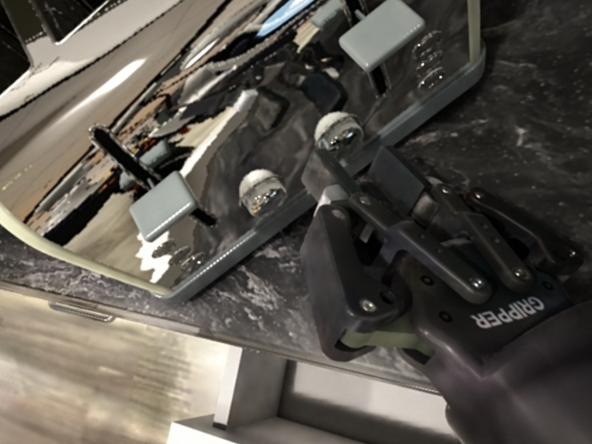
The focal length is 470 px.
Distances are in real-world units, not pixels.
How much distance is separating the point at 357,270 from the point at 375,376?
13.9 centimetres

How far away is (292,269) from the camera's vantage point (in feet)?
1.073

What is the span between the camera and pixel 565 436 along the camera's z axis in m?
0.145

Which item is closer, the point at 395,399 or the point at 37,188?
the point at 37,188

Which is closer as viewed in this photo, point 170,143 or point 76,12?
point 170,143

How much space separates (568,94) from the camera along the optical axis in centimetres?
30.6

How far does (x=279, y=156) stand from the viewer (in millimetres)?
262

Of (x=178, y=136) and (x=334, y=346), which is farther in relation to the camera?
(x=178, y=136)

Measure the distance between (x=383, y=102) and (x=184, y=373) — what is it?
1109 mm

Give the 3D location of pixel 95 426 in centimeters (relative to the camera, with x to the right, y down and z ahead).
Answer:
(-54.7, 55.8, 125.6)

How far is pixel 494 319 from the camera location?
18.5 cm

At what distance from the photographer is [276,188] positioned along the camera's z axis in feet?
0.890

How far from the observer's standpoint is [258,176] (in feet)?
0.873

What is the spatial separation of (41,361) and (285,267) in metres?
1.343

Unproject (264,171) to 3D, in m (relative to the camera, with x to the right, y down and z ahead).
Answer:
(-0.018, -0.029, 0.265)

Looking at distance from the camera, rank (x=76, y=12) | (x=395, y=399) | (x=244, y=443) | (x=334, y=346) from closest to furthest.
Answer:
(x=334, y=346) → (x=76, y=12) → (x=244, y=443) → (x=395, y=399)

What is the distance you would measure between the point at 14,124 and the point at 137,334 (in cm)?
119.5

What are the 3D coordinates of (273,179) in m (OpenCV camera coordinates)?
(-0.013, -0.025, 0.276)

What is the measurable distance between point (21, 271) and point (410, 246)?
0.355 metres

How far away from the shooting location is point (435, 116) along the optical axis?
0.327m

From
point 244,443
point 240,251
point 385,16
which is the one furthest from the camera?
point 244,443

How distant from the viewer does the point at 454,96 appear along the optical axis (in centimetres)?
31.0

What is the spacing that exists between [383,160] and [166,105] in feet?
0.406
